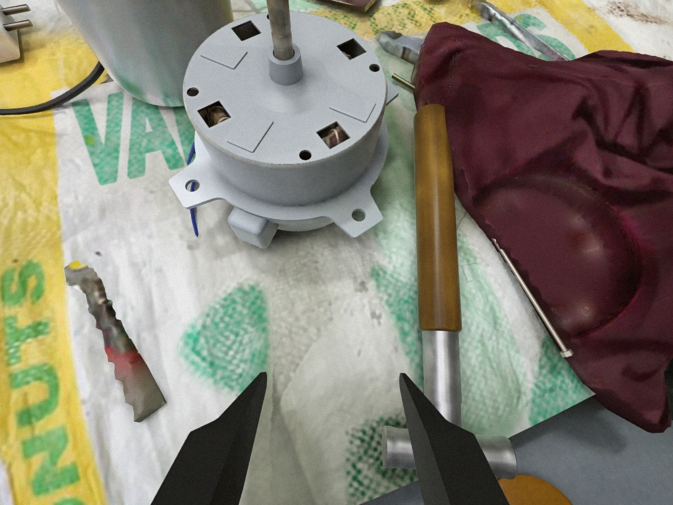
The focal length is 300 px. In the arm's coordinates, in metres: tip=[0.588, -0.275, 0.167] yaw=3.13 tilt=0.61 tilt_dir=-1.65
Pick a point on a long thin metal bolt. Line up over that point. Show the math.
Long thin metal bolt: pixel (569, 352)
Spot straight below the gripper: (328, 367)
Offset right in the picture ≈ 0.154 m
Offset up in the picture ≈ 0.010 m
Picture right, in the arm's axes = (cos(yaw), sin(yaw)) = (cos(3.13), sin(3.13)) = (-1.000, 0.012)
Picture up, in the arm's axes = (-sin(yaw), cos(yaw)) = (-0.012, -1.000)
Move = offset right × picture right + offset up × picture up = 0.154 × (-1.000, 0.012) + 0.010 × (-0.012, -1.000) = (-0.154, -0.008) m
Target = tip + move = (0.588, -0.275) + (-0.154, -0.008) = (0.434, -0.283) m
Length of the move = √((-0.154)² + (-0.008)²) = 0.154 m
Lined up already (within 0.02 m)? 0.154 ≥ 0.02, so no
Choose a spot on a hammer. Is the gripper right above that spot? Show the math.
Hammer: pixel (436, 209)
Spot straight below the gripper: (328, 367)
Offset right in the picture ≈ 0.069 m
Offset up in the picture ≈ 0.098 m
Picture right, in the arm's axes = (cos(yaw), sin(yaw)) = (cos(3.13), sin(3.13)) = (-1.000, 0.012)
Picture up, in the arm's axes = (-sin(yaw), cos(yaw)) = (-0.012, -1.000)
Move = offset right × picture right + offset up × picture up = 0.069 × (-1.000, 0.012) + 0.098 × (-0.012, -1.000) = (-0.070, -0.097) m
Target = tip + move = (0.588, -0.275) + (-0.070, -0.097) = (0.518, -0.372) m
Length of the move = √((-0.070)² + (-0.097)²) = 0.120 m
Lined up (within 0.02 m)? 0.120 ≥ 0.02, so no
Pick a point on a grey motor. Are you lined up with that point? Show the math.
Grey motor: pixel (261, 120)
Spot straight below the gripper: (328, 367)
Offset right in the picture ≈ -0.035 m
Offset up in the picture ≈ 0.111 m
Picture right, in the arm's axes = (cos(yaw), sin(yaw)) = (cos(3.13), sin(3.13)) = (-1.000, 0.012)
Picture up, in the arm's axes = (-sin(yaw), cos(yaw)) = (-0.012, -1.000)
Move = offset right × picture right + offset up × picture up = -0.035 × (-1.000, 0.012) + 0.111 × (-0.012, -1.000) = (0.034, -0.111) m
Target = tip + move = (0.588, -0.275) + (0.034, -0.111) = (0.622, -0.386) m
Length of the move = √(0.034² + (-0.111)²) = 0.116 m
Lined up (within 0.02 m)? 0.116 ≥ 0.02, so no
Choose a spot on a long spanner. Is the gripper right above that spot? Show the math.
Long spanner: pixel (525, 36)
Spot straight below the gripper: (328, 367)
Offset right in the picture ≈ 0.188 m
Offset up in the picture ≈ 0.300 m
Picture right, in the arm's axes = (cos(yaw), sin(yaw)) = (cos(3.13), sin(3.13)) = (-1.000, 0.012)
Picture up, in the arm's axes = (-sin(yaw), cos(yaw)) = (-0.012, -1.000)
Move = offset right × picture right + offset up × picture up = 0.188 × (-1.000, 0.012) + 0.300 × (-0.012, -1.000) = (-0.192, -0.298) m
Target = tip + move = (0.588, -0.275) + (-0.192, -0.298) = (0.396, -0.573) m
Length of the move = √((-0.192)² + (-0.298)²) = 0.354 m
Lined up (within 0.02 m)? 0.354 ≥ 0.02, so no
